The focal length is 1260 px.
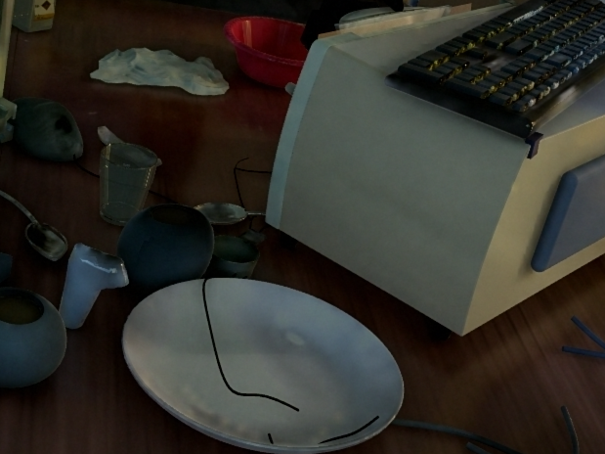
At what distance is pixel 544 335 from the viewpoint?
1147mm

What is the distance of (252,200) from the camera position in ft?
4.108

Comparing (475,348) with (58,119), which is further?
(58,119)

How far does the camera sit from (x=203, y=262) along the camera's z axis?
3.401 ft

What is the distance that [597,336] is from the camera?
3.834 feet

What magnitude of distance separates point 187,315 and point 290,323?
0.088m

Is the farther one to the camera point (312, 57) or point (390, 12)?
point (390, 12)

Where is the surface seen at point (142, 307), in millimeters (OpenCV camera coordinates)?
(-124, 62, 977)

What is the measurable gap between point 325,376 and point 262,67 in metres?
0.603

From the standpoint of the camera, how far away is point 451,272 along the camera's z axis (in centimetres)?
105.0

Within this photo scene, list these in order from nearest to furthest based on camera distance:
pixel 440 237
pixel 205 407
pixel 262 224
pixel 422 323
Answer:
pixel 205 407 < pixel 440 237 < pixel 422 323 < pixel 262 224

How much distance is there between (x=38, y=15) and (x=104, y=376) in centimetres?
68.2

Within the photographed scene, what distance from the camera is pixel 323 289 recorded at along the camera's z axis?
1129 mm

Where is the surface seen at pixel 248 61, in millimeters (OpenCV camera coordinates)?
(-64, -199, 1515)

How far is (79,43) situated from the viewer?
1513 millimetres

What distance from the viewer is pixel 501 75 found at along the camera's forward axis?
3.442ft

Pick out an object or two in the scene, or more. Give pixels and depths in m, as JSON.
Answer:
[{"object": "white crumpled paper towel", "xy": [161, 73], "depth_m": 1.464}, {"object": "spoon", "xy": [49, 243], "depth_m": 1.088}, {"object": "clear drinking cup", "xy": [124, 189], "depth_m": 1.120}, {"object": "black keyboard", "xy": [536, 42], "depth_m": 1.168}]

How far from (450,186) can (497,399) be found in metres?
0.179
